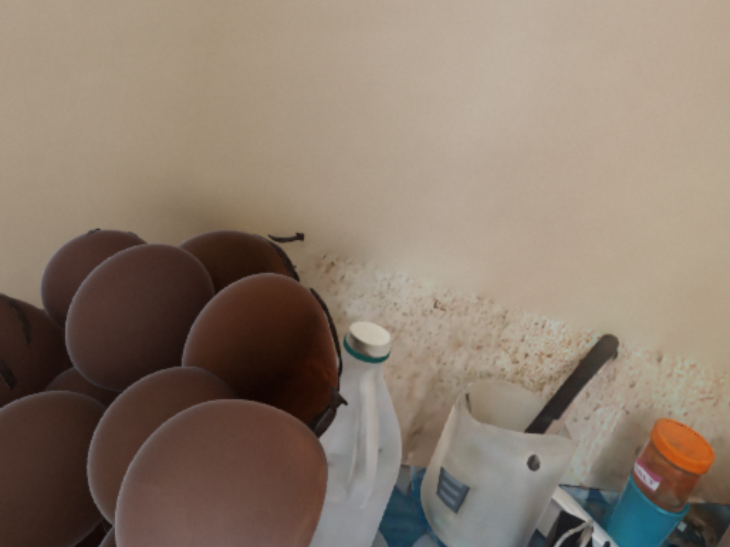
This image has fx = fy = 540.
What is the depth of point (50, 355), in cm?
41.1
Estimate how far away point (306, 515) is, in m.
0.234
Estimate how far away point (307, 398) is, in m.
0.346
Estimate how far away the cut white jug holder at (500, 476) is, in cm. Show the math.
Actual span ≈ 13.7 cm
Opposite edges: (437, 443), (549, 501)
Span in pixels = √((549 - 437)² + (501 - 443)²) = 126 px
Distance from the camera = focal length · actual span / span in pixels = 540 · 13.7 / 126 = 58.7 cm
